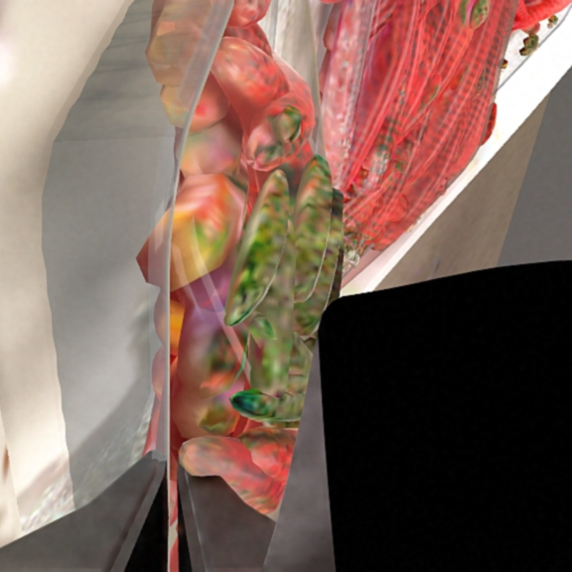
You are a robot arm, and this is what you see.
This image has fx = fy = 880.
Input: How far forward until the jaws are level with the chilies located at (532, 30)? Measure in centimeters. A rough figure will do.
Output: about 28 centimeters
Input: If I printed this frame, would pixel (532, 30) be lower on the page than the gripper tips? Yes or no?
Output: no
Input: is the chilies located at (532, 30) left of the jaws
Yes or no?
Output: no
